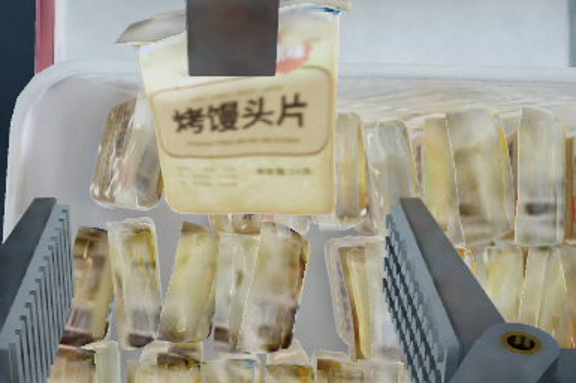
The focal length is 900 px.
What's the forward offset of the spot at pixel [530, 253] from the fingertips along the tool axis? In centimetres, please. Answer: 18.5
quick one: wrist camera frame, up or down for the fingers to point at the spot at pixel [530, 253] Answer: down
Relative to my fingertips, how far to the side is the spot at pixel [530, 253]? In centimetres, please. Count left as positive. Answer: -13.8
